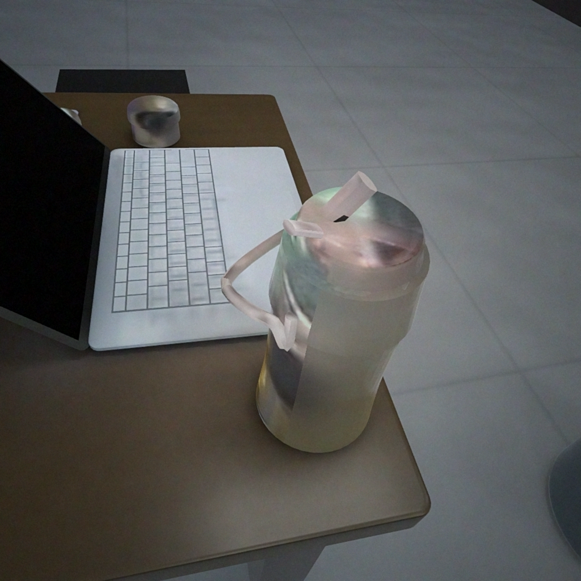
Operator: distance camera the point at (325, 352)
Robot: Close to 262 millimetres.
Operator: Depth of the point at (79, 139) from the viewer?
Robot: That's 545 millimetres.
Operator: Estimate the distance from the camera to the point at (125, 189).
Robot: 542 millimetres or so.
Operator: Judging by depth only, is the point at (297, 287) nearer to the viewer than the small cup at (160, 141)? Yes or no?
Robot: Yes
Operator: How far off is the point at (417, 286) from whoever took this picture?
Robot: Estimated at 244 millimetres.
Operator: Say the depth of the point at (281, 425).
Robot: 350 millimetres.
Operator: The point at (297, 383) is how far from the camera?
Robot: 303 millimetres.
